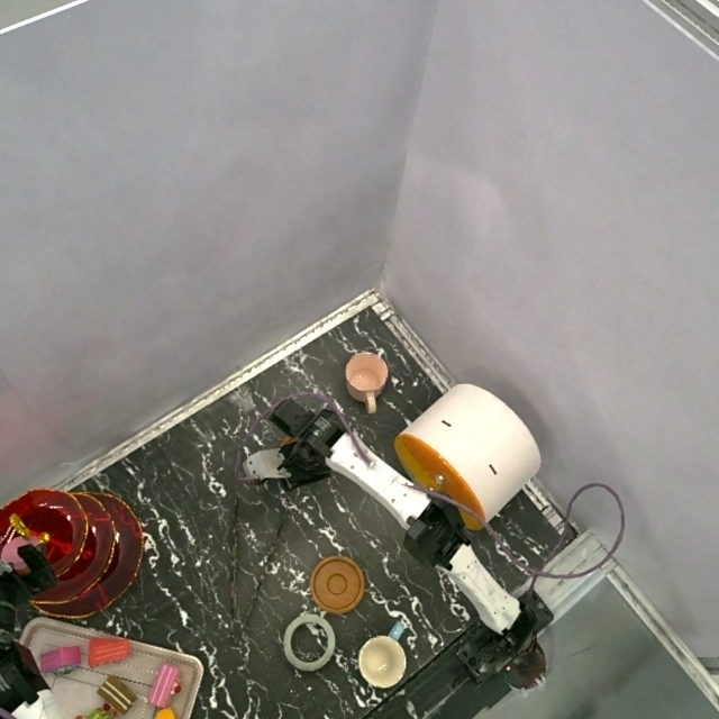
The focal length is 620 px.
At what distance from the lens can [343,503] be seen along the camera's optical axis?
132.9cm

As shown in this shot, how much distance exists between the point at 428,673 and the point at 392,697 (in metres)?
0.081

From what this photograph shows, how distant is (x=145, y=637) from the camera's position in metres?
1.199

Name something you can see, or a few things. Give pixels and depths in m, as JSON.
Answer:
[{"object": "brown striped cake", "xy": [110, 694], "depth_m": 1.132}, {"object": "pink mug", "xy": [363, 367], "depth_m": 1.436}, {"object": "reddish brown wooden coaster", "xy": [337, 589], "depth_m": 1.254}, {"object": "white cylinder", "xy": [460, 454], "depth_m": 1.126}, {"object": "pink striped cake", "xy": [162, 686], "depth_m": 1.140}, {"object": "blue mug", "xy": [376, 658], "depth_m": 1.203}]

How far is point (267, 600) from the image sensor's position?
1.240 meters

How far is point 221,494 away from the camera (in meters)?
1.320

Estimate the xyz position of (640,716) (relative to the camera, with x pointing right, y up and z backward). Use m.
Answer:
(0.540, -0.685, -1.200)

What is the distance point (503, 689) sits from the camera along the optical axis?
1.202 m

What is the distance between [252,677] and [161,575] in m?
0.266

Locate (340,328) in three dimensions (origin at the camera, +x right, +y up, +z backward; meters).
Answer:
(-0.045, 0.074, -1.501)

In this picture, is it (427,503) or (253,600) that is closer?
(427,503)

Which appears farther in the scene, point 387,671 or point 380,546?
point 380,546

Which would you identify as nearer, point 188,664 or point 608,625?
point 188,664

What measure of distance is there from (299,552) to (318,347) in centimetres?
46.6

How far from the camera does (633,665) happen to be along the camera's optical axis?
1.236m

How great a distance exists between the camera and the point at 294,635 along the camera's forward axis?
1218 mm

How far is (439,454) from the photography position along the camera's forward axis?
112.7cm

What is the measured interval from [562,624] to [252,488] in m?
0.691
